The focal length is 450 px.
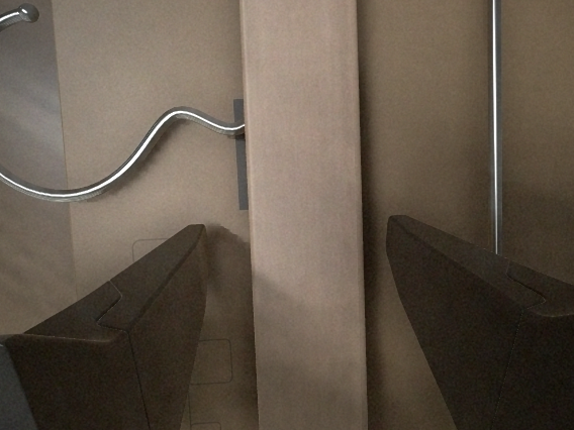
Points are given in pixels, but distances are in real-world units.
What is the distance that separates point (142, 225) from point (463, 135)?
0.088m

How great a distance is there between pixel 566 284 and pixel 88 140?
109mm

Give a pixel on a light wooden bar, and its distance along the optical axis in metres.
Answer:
[305, 97], 0.105 metres

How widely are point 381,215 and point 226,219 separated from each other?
0.041 metres

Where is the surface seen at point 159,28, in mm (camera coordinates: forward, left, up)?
(112, 32, 47)

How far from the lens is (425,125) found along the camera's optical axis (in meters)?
0.118

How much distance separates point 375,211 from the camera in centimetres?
11.9

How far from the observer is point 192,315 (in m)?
0.093

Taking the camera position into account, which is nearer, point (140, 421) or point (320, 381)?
point (140, 421)

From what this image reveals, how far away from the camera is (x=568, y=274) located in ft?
0.406

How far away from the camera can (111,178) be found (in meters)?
0.109

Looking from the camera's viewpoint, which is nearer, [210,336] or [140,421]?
[140,421]

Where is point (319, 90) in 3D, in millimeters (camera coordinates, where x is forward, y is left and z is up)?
(105, -8, 29)

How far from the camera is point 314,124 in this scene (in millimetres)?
105

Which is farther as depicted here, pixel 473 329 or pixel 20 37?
pixel 20 37

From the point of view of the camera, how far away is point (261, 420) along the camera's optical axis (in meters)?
0.111

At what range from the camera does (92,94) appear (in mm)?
113

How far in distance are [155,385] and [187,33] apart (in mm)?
84
